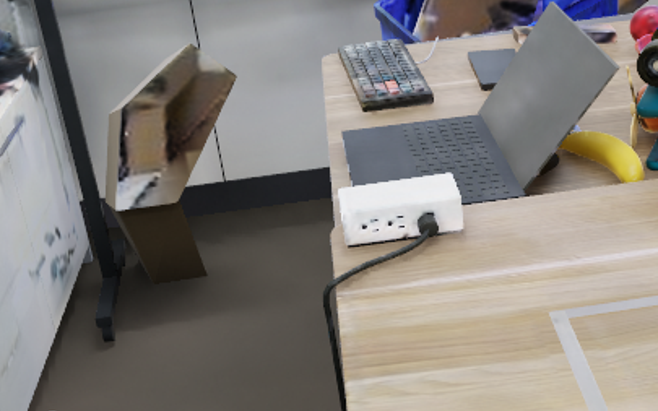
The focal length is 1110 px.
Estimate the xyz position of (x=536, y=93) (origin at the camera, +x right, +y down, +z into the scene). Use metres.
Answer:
(0.286, -0.154, 1.516)

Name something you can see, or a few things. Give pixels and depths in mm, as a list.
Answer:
- banana (621,155): 1442 mm
- white power strip (442,200): 1269 mm
- keyboard (390,62): 1904 mm

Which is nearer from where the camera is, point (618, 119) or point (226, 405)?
point (618, 119)

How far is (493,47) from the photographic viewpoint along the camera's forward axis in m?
1.98

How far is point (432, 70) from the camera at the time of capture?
6.269 ft

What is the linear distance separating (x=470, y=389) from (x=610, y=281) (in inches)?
9.07

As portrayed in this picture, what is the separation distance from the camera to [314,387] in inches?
100.40

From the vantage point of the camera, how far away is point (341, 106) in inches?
71.30

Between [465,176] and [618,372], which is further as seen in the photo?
[465,176]

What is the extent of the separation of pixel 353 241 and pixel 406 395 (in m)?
0.30

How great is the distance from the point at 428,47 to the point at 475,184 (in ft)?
2.08

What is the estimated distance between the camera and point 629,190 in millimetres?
1332

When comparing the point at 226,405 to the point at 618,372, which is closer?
the point at 618,372

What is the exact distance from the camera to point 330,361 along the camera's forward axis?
2637 millimetres

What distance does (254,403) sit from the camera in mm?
2523

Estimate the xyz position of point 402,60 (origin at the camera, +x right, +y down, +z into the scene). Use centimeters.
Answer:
(12.6, -24.8, 190.3)

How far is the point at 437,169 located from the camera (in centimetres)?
149.9

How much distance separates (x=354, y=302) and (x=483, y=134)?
49.9 cm
